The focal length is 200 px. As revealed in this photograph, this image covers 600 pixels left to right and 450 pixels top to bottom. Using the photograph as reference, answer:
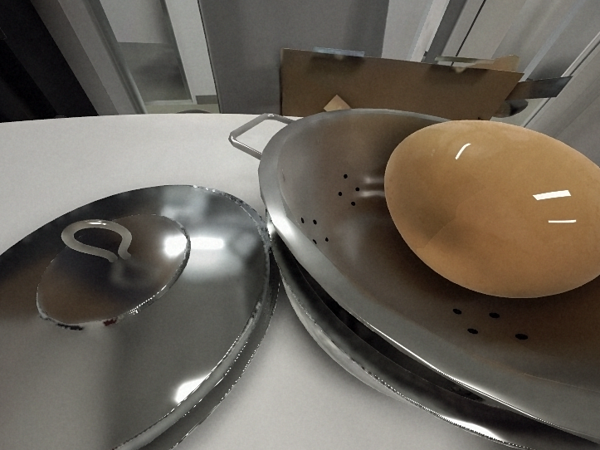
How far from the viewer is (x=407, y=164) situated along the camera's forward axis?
0.063 meters

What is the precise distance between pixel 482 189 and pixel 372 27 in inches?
26.40

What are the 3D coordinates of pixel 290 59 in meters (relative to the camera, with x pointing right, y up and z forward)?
(-0.018, 0.328, 0.395)

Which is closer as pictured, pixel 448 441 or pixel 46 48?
pixel 448 441

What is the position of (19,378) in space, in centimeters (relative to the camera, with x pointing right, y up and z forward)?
(-5.9, -3.2, 4.1)

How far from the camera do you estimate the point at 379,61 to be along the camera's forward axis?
38.0 cm

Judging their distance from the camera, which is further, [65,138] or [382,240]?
[65,138]

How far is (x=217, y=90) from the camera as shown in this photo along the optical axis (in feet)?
1.073

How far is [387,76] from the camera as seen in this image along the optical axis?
39.7 centimetres

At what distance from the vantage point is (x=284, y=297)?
0.224 feet

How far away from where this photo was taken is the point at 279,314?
6.5 cm

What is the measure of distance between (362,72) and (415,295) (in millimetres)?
467

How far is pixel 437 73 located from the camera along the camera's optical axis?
0.382 metres

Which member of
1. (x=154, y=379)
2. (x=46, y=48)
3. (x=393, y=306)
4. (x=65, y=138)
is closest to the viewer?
(x=154, y=379)

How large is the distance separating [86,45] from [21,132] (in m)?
0.607

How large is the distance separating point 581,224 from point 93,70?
2.786ft

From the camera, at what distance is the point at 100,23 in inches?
17.86
